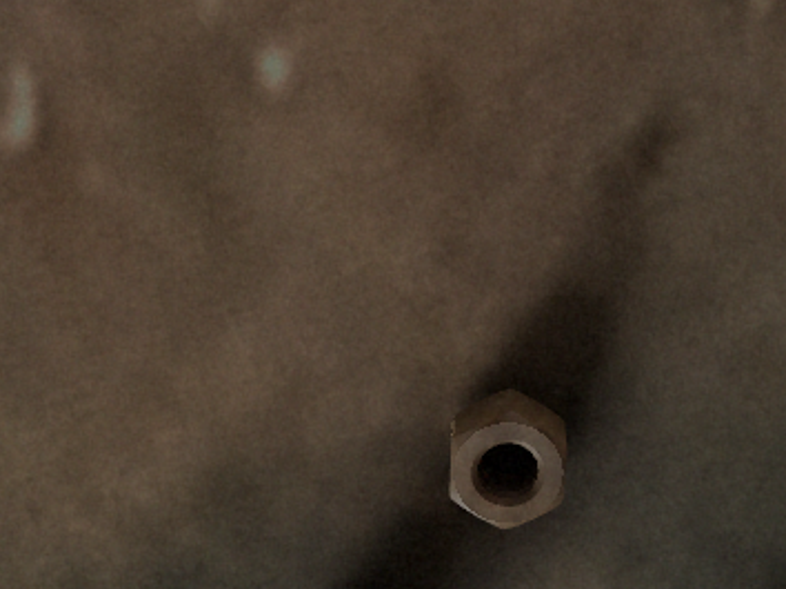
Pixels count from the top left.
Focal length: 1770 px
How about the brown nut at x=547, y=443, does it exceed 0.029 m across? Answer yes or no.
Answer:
No.
